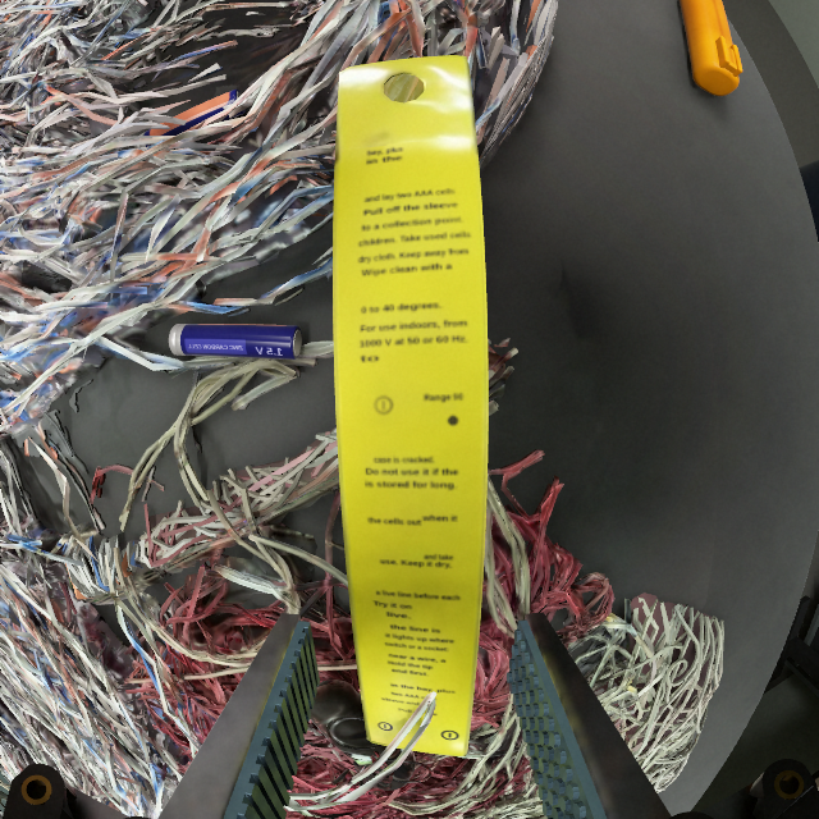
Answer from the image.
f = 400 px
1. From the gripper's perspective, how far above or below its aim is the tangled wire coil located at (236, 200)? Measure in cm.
up: 11.3
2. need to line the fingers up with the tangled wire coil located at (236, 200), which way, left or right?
left
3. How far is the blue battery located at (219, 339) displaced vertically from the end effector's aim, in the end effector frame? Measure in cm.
up: 7.9
